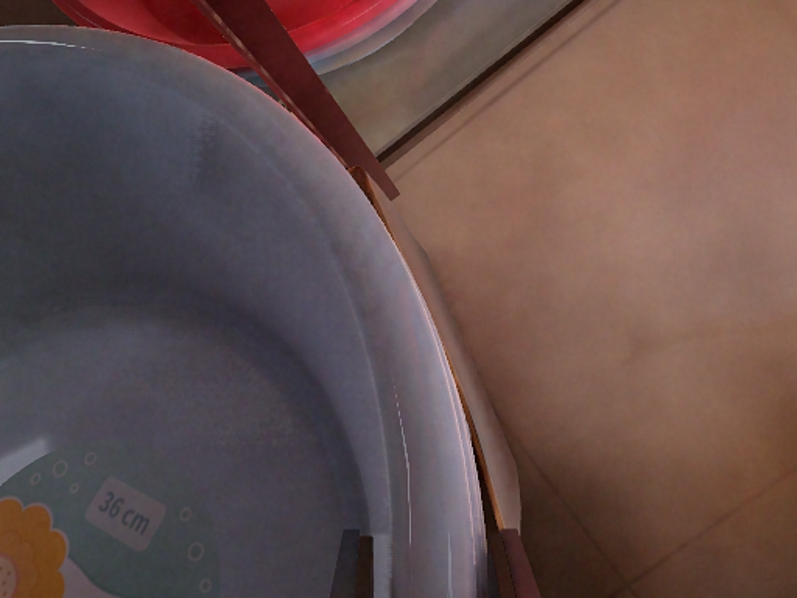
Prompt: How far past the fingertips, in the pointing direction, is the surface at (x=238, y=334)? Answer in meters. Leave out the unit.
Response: 0.156

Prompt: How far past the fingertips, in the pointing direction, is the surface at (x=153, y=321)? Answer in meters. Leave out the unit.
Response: 0.172

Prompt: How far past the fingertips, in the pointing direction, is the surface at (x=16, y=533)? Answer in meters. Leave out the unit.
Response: 0.113

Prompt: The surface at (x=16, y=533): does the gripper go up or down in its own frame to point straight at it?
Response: down

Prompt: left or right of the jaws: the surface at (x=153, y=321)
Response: left

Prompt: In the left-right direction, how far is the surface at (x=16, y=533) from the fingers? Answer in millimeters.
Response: left: 173

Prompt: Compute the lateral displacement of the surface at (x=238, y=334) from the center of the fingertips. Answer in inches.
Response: left: 3.2

